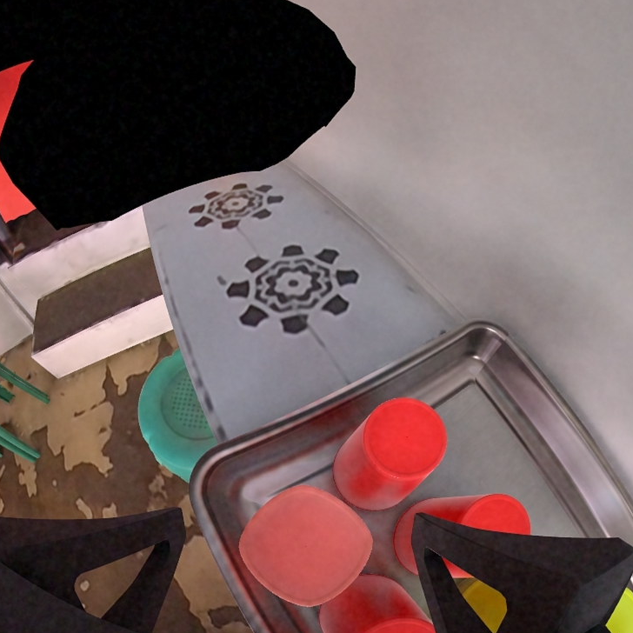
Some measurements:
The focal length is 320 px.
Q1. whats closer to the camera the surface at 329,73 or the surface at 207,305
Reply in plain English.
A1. It looks like the surface at 329,73 is nearer.

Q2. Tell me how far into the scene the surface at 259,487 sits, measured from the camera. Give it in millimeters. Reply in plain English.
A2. Somewhere near 245mm.

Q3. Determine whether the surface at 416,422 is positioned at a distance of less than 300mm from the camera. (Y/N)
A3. Y

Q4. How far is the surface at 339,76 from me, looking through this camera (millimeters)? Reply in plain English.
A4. Approximately 14mm.

